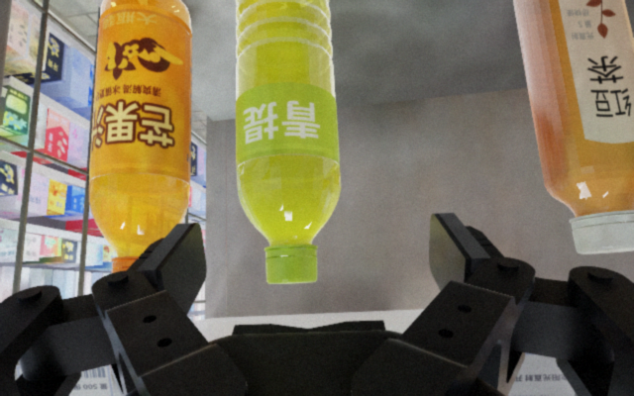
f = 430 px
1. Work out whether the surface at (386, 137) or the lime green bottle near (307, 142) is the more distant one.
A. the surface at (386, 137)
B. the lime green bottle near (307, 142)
A
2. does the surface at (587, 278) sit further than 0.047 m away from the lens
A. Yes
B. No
A
